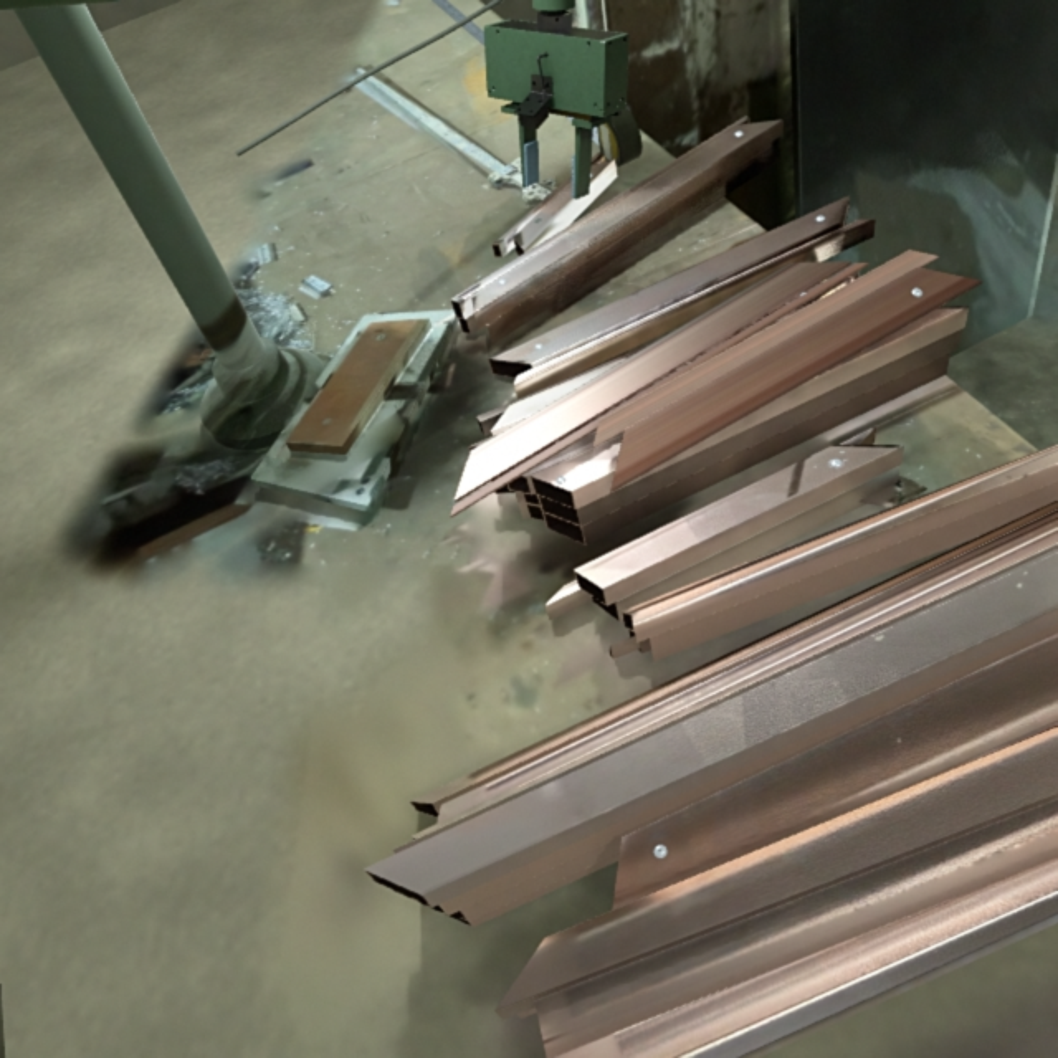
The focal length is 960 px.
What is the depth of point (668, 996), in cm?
53.6
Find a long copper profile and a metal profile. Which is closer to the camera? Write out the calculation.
Long copper profile: at (518, 280), depth: about 98.7 cm
Metal profile: at (691, 713), depth: about 61.0 cm
Depths: 61.0 < 98.7
Answer: metal profile
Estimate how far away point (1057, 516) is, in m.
0.72
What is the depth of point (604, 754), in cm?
60.6
